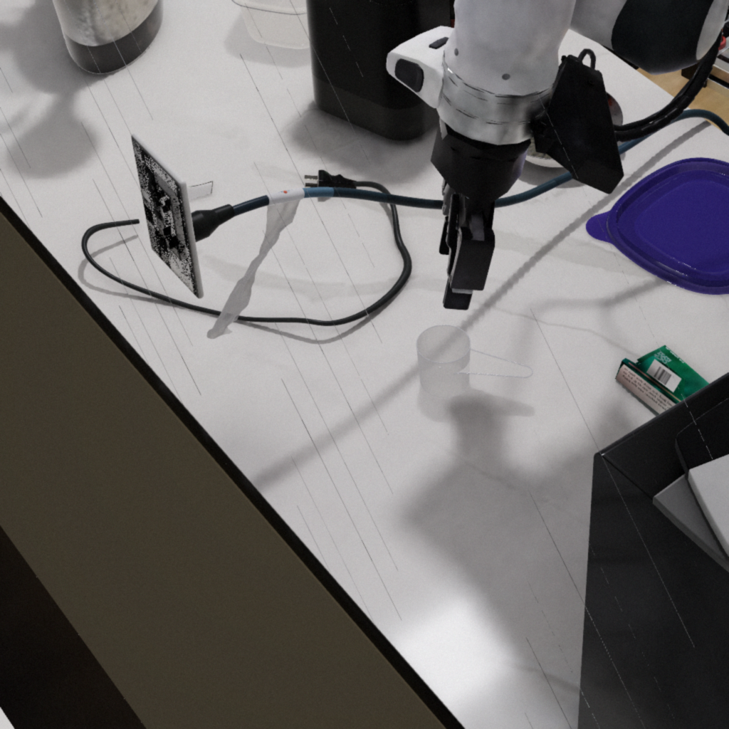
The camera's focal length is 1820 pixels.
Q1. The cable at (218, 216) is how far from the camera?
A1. 1.46 m

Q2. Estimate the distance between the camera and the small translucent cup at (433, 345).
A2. 1.62 m

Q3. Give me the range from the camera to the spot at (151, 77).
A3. 1.97 m

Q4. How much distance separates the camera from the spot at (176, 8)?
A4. 2.06 m

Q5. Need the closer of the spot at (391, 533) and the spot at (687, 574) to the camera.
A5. The spot at (687, 574)

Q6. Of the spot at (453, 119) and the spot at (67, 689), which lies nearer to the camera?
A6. The spot at (453, 119)

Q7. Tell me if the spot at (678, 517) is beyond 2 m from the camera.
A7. No

